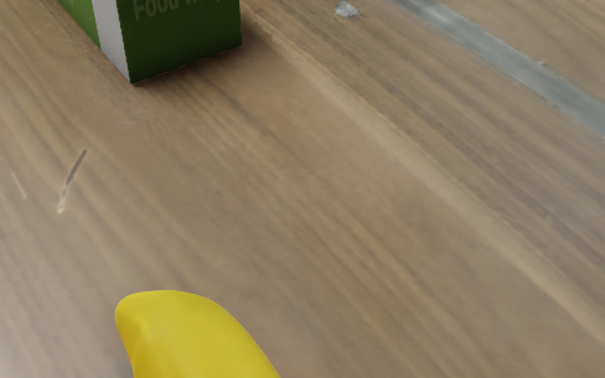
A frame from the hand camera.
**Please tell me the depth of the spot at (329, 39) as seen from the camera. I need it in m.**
Depth: 0.423 meters.

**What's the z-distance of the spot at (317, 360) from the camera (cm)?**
The camera is 28.1 centimeters from the spot at (317, 360).

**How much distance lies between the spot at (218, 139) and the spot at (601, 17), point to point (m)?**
roughly 0.204 meters

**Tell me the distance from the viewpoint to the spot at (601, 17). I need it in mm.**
Around 433 millimeters.

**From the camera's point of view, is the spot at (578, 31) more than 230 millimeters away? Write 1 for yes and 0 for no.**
1

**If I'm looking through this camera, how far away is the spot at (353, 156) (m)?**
0.357 meters or so.

